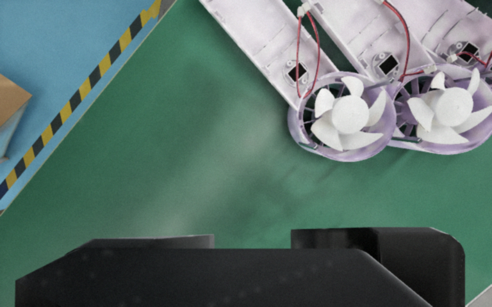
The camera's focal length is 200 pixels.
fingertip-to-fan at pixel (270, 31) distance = 15.0 cm
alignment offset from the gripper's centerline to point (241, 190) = 0.8 cm left, then 1.9 cm up
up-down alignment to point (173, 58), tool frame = 13.4 cm up
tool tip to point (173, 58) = 15.6 cm
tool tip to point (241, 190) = 6.9 cm
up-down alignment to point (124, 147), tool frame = 5.9 cm up
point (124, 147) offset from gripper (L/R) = 11.2 cm left
